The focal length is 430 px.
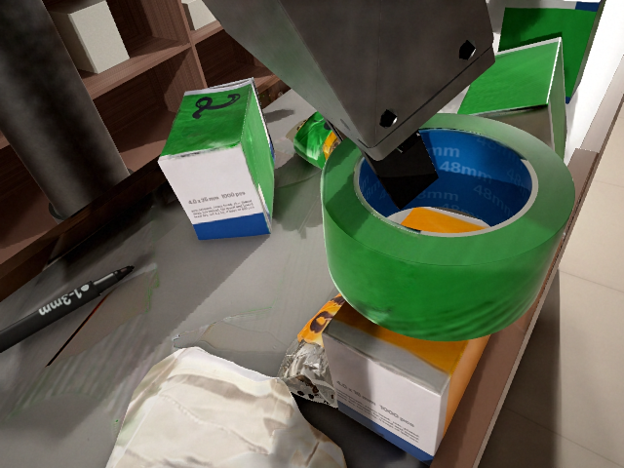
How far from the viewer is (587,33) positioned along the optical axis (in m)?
0.460

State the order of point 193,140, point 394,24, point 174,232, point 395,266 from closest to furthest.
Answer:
point 394,24 → point 395,266 → point 193,140 → point 174,232

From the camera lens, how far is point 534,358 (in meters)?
1.338

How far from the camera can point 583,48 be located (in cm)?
47.0

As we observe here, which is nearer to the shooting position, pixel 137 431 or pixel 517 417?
pixel 137 431

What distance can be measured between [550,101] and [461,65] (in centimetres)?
25.0

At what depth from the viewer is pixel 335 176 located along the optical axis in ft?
0.637

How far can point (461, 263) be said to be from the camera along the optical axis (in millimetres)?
149

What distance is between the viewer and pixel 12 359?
345mm

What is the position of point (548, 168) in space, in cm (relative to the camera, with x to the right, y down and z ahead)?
(9.8, -2.7, 17.8)

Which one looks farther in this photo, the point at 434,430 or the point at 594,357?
the point at 594,357

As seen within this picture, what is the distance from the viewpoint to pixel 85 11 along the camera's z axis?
141.4 cm

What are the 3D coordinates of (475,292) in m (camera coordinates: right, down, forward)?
(0.060, 0.022, 0.158)

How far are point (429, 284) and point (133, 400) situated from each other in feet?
0.796

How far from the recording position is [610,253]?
62.75 inches

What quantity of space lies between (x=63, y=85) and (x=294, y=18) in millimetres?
653

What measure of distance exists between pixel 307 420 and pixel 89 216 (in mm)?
308

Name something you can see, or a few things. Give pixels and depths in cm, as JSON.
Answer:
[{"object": "green box", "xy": [219, 128], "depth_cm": 37.9}, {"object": "green tape roll", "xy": [378, 265], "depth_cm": 16.3}, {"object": "black marker pen", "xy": [35, 319], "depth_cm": 35.3}, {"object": "brown wooden furniture", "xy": [94, 212], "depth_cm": 44.3}]
